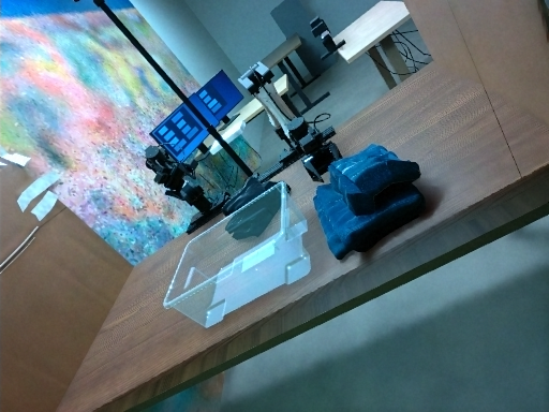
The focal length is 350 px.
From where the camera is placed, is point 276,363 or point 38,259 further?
point 276,363

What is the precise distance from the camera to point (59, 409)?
116.1 centimetres

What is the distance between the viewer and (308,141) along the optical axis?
3.095 ft

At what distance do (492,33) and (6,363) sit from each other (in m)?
1.605

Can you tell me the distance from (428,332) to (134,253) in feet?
4.787

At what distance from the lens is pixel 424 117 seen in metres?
1.022

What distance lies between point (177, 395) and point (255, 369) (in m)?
0.407

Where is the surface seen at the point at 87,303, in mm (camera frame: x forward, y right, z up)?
(1472, -786, -407)

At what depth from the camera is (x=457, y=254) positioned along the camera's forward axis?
2.065 ft

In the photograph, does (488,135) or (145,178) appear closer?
(488,135)

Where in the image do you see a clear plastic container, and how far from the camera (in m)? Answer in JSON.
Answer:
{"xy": [271, 234], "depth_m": 1.066}

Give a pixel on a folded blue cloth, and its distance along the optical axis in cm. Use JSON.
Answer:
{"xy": [367, 173], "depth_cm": 71.6}

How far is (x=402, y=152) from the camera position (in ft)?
3.143

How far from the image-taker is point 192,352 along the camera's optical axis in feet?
2.978

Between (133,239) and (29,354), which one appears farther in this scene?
(133,239)

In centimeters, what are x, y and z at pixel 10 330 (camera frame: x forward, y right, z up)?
(117.8, -88.9, -42.0)

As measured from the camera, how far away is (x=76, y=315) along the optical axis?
1.403 metres

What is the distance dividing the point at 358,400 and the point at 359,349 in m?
0.214

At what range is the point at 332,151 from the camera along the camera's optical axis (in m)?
0.965
